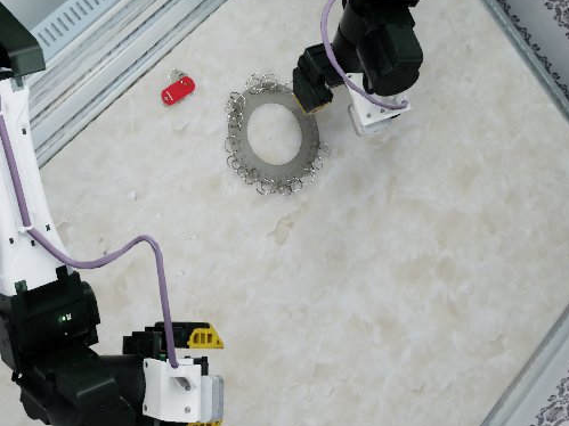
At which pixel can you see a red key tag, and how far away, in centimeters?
(184, 89), 145.8 centimeters

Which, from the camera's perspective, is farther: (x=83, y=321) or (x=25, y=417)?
(x=25, y=417)

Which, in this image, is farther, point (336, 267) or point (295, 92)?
point (336, 267)

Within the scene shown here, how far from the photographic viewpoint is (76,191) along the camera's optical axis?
138.1 cm

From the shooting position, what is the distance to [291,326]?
150.7 centimetres

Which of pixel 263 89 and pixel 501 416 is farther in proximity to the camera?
pixel 501 416

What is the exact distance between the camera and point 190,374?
100.7cm

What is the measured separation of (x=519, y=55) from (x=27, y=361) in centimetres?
103.7

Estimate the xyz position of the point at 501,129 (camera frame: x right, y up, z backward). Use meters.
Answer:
(0.332, 0.128, -1.722)

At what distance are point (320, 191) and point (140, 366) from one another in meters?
0.552

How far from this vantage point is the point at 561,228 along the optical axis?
176.1 centimetres

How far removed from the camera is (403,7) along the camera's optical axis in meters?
1.295

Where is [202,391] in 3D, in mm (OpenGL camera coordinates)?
(-74, -161, -1021)

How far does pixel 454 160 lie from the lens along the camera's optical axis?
5.483 ft

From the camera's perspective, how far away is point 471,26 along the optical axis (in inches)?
67.51

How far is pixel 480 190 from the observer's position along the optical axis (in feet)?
5.542

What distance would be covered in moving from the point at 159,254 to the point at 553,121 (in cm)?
99.6

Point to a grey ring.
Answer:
(244, 103)

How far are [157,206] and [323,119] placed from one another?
0.281 metres
